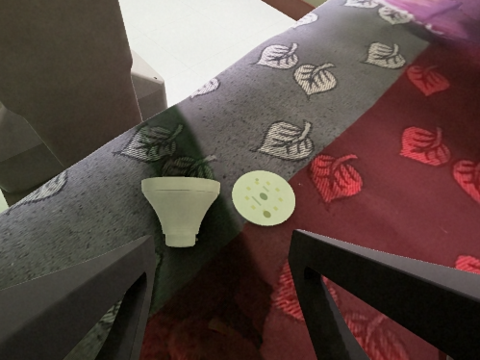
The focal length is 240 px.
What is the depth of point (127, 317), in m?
0.074
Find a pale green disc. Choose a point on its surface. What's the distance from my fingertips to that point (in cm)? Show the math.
Where the fingertips would meet: pixel (221, 248), depth ≈ 9.3 cm
Pale green disc: pixel (260, 208), depth ≈ 20.8 cm
Ahead = object depth - fingertip depth = 20.8 - 9.3 = 11.5 cm
Right of the fingertips ≈ 4.1 cm
Down from the fingertips ≈ -1.6 cm
Straight-line distance = sqrt(ahead^2 + right^2 + down^2) = sqrt(11.5^2 + 4.1^2 + (-1.6)^2) = 12.3 cm
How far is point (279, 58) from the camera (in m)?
0.309
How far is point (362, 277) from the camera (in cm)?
5.2
